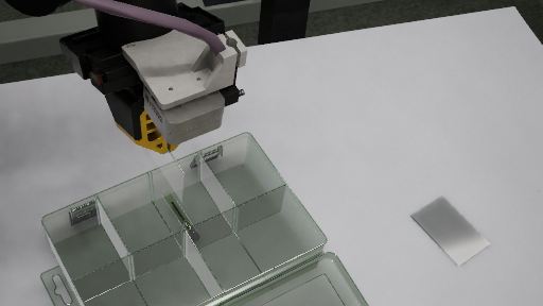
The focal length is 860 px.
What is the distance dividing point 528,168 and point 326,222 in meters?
0.203

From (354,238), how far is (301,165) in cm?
8.7

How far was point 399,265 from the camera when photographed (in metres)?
0.719

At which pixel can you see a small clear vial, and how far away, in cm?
(173, 202), 72.7 cm

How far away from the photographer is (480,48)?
34.87 inches

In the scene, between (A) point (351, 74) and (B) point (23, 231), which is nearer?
(B) point (23, 231)

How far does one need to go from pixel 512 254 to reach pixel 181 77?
0.350 m

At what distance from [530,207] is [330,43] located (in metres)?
0.258

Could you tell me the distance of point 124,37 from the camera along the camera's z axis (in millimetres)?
578

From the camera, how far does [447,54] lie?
0.876m

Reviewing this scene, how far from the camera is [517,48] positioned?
2.918ft

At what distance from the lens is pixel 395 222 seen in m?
0.745

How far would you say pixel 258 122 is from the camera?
0.803m

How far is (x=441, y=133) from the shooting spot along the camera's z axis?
0.811m

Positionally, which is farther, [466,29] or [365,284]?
[466,29]

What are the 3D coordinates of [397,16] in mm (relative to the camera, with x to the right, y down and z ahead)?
(272, -295, 1858)

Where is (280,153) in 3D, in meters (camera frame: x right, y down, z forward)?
(0.008, 0.000, 0.782)

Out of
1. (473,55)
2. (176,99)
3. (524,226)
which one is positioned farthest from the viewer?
(473,55)
